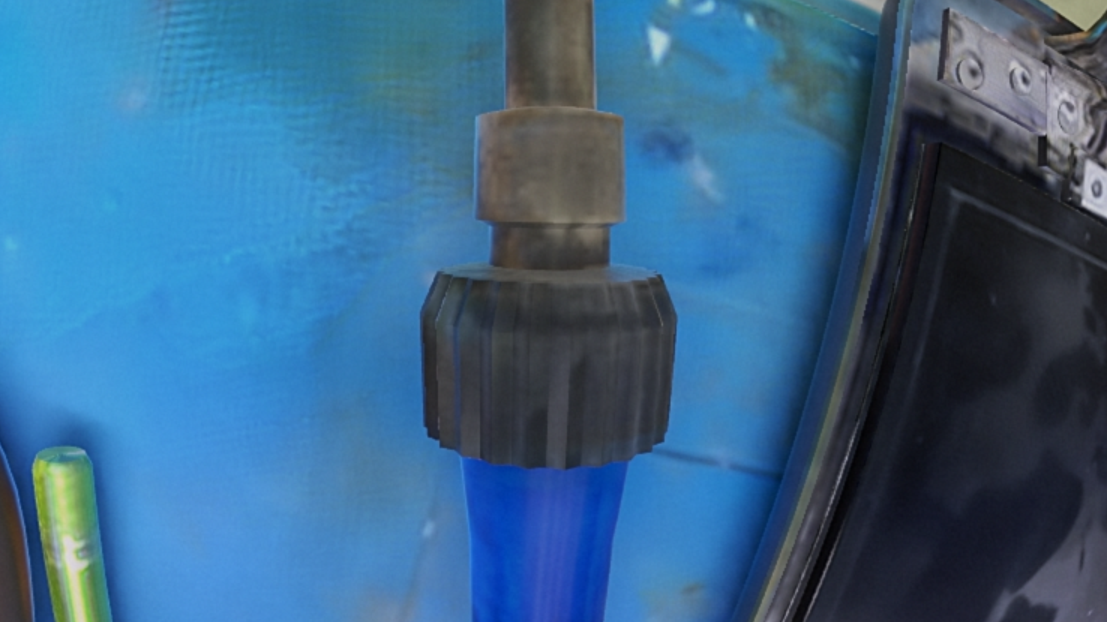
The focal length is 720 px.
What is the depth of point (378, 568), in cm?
9.0
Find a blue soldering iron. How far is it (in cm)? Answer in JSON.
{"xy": [510, 357], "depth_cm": 4.2}
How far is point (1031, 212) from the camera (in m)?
0.076
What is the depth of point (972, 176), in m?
0.075
